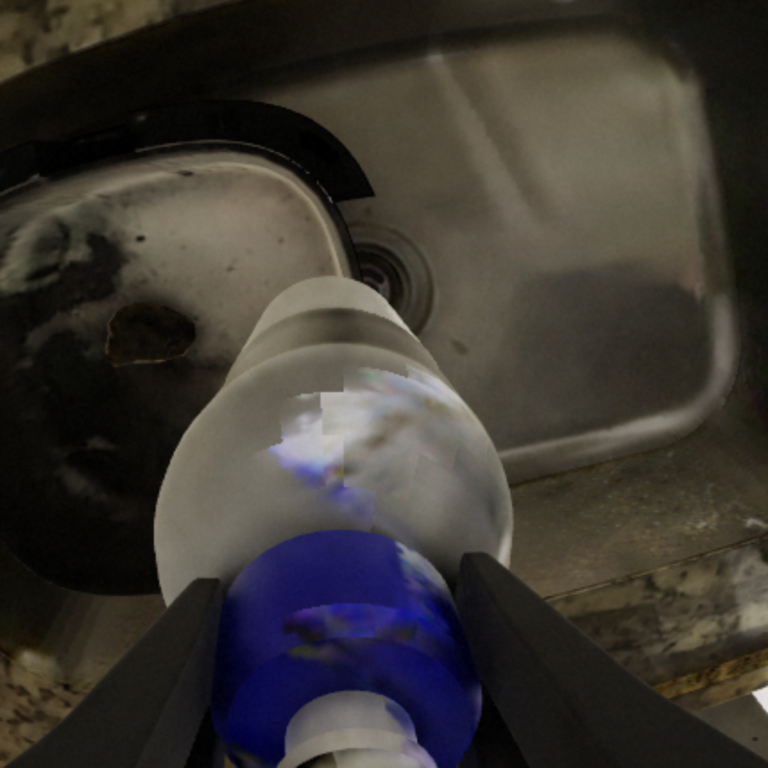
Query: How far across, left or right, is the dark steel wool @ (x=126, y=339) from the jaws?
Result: left by 0.124 m
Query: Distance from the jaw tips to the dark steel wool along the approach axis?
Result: 0.343 m
